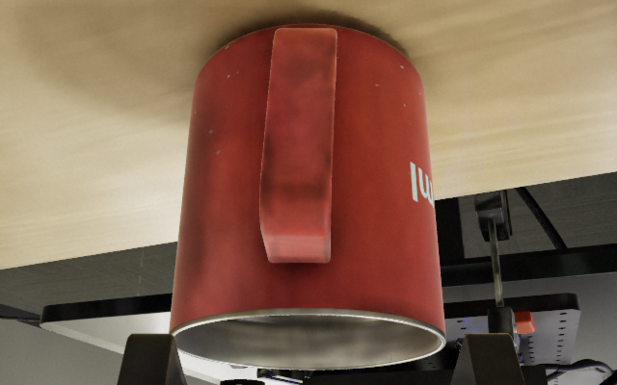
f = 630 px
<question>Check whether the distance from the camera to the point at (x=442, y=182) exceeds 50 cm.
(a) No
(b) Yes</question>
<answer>(a) No</answer>
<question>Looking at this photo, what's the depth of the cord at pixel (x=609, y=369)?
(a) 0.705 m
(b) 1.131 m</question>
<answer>(a) 0.705 m</answer>
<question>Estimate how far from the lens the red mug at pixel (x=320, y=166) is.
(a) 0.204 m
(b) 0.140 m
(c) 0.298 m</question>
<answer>(b) 0.140 m</answer>
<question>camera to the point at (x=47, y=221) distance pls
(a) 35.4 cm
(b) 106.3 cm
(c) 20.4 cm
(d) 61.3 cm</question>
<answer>(a) 35.4 cm</answer>
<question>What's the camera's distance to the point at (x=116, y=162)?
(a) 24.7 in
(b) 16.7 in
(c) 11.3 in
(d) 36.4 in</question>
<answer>(c) 11.3 in</answer>
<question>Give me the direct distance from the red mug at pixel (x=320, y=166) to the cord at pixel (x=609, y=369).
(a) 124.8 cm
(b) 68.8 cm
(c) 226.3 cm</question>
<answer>(b) 68.8 cm</answer>
